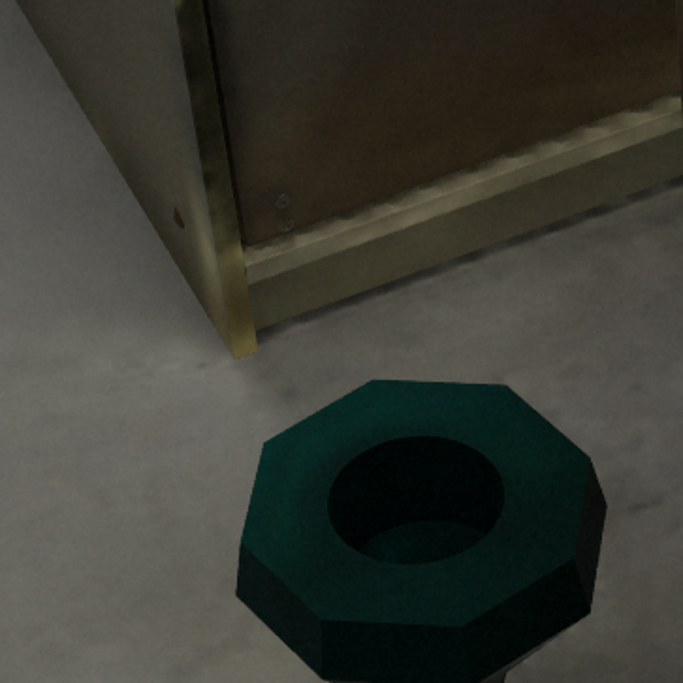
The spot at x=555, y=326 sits 6.3 feet from the camera.
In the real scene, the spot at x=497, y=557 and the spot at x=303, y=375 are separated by 1.3 feet, point to point.
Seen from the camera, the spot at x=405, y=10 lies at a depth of 6.1 feet.
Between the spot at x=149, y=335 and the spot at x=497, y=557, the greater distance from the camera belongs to the spot at x=149, y=335.
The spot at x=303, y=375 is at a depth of 6.3 feet.
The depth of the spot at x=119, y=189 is 6.6 feet.
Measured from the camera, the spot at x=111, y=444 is 6.2 feet away.
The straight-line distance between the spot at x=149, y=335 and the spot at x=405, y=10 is 0.7 feet.
